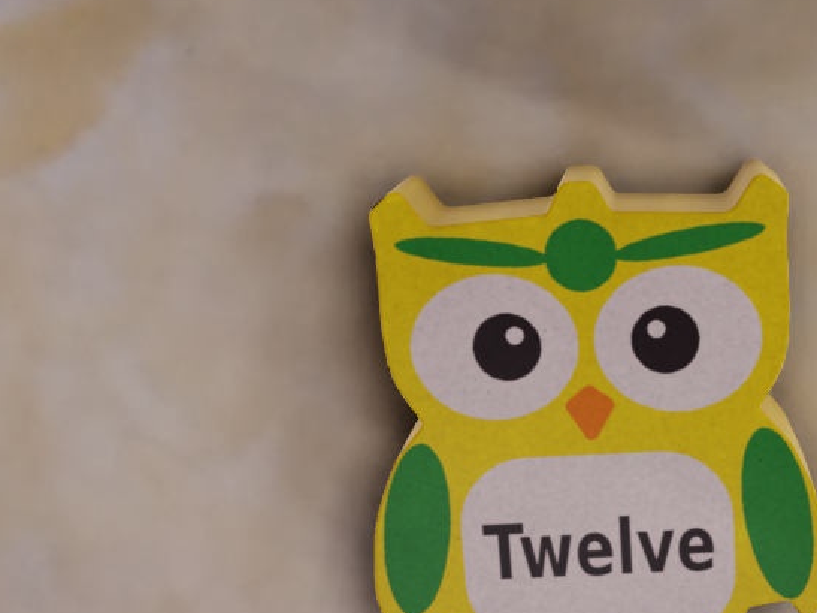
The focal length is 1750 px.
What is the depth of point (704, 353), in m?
0.206
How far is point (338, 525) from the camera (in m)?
0.232
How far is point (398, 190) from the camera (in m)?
0.202
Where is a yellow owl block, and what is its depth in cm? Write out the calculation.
Position in the image: (648, 350)
Edges: (392, 464), (800, 446)
Size in the image = sqrt((800 - 392)**2 + (464 - 446)**2) = 408 px
Real size ~ 4.9 cm
Distance = focal length * real size / size in the image = 1750 * 4.9 / 408 = 21.0 cm
